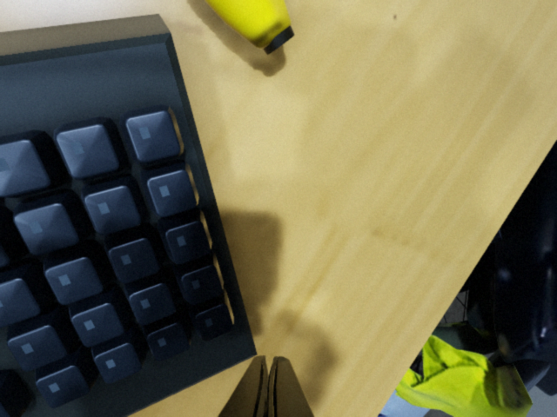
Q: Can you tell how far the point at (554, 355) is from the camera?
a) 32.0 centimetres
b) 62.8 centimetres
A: b) 62.8 centimetres
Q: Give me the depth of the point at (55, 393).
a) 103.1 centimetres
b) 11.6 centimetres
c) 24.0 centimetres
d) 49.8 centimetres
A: b) 11.6 centimetres
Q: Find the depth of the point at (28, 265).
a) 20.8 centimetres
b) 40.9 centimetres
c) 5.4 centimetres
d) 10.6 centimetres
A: d) 10.6 centimetres
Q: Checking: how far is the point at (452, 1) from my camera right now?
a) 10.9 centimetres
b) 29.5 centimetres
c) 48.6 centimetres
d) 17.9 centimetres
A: d) 17.9 centimetres
